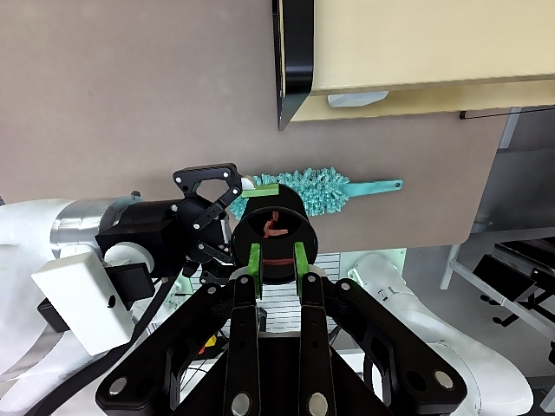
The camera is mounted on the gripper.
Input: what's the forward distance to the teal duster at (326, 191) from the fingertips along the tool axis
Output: 9.4 inches
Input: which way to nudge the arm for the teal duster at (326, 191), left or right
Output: Right
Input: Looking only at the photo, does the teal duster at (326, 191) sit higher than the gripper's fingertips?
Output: Yes
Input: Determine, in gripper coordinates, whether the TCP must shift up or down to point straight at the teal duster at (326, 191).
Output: Down
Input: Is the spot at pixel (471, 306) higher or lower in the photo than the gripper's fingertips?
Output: Lower
